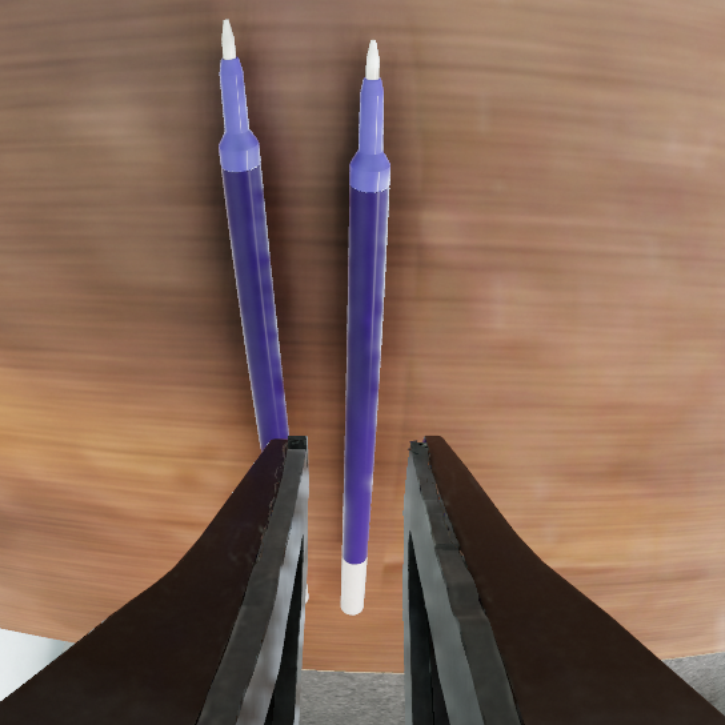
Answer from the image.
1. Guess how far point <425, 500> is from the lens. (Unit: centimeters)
7.6cm
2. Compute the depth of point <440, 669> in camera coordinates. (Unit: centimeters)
6.0cm
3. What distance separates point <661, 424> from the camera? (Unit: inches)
4.9in
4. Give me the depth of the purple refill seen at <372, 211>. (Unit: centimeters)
9.1cm
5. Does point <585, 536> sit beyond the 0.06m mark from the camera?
yep
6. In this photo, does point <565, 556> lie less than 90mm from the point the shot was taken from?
nope
